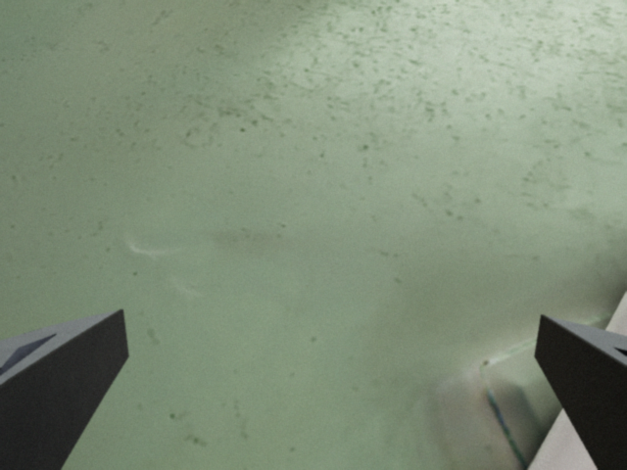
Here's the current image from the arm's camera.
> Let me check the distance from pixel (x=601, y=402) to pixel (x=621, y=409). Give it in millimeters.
Close to 6 mm.
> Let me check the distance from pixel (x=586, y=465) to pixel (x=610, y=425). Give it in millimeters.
Close to 170 mm.
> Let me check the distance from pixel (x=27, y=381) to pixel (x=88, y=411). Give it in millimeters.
Close to 22 mm.
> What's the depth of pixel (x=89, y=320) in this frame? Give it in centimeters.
Roughly 11.3 cm from the viewpoint.
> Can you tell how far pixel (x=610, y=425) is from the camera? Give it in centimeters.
Approximately 9.5 cm.
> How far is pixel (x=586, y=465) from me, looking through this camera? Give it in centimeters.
I'd estimate 23.8 cm.
